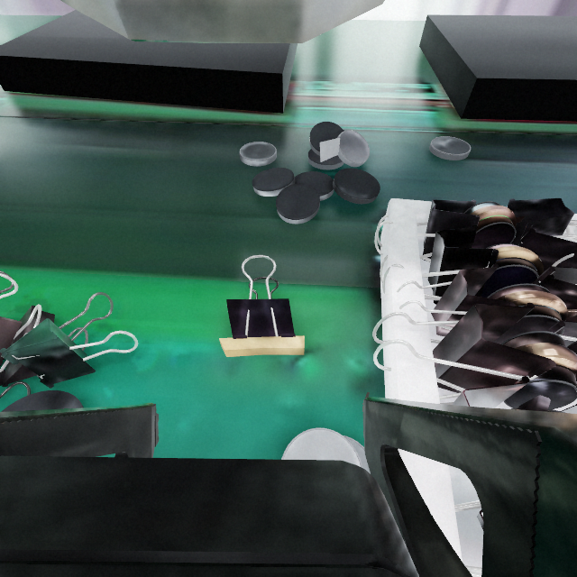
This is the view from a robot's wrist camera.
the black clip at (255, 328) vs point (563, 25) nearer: black clip at (255, 328)
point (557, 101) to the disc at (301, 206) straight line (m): 0.358
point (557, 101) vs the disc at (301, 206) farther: point (557, 101)
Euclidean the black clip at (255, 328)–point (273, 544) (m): 0.187
